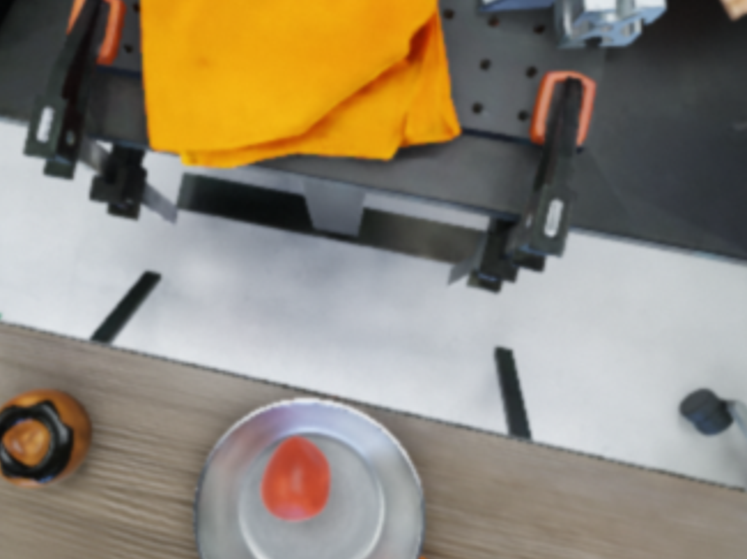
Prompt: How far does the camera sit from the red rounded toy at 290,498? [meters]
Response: approx. 0.324 meters

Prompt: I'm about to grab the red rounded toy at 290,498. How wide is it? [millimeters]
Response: approx. 40 millimeters

